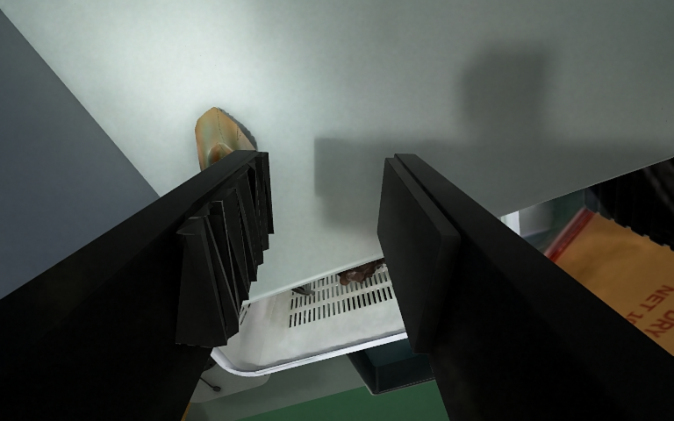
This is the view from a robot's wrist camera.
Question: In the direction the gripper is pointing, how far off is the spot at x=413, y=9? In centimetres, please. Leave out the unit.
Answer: 4.4

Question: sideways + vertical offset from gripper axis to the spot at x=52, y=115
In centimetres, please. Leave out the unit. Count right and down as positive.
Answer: -11.9, -2.0

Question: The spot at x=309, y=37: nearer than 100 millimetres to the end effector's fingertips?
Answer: yes

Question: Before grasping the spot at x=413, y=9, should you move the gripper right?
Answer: yes

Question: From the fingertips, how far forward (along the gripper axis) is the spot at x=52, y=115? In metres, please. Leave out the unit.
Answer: 0.043

